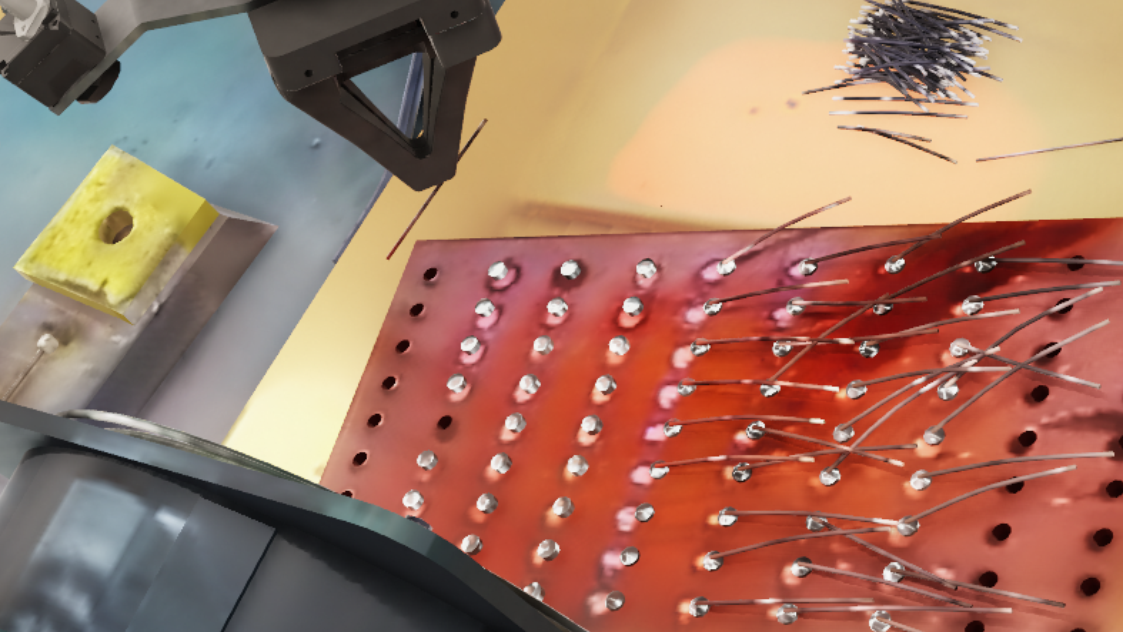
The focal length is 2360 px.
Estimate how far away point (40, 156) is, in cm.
105.4
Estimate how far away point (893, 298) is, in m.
0.716
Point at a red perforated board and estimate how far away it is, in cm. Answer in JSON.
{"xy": [1113, 420], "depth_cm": 65.3}
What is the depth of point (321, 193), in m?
0.949
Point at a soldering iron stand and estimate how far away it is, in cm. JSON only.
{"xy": [79, 358], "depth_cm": 92.8}
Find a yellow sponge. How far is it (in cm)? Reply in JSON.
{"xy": [93, 281], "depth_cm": 93.6}
